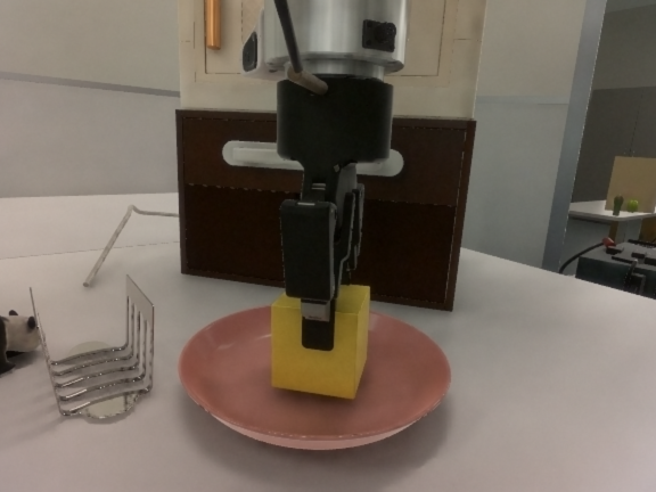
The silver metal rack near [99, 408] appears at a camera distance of 280 millimetres.
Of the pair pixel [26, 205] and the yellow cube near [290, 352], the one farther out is pixel [26, 205].
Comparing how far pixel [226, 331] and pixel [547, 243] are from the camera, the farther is pixel [547, 243].
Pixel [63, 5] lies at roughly 1094 millimetres from the camera.
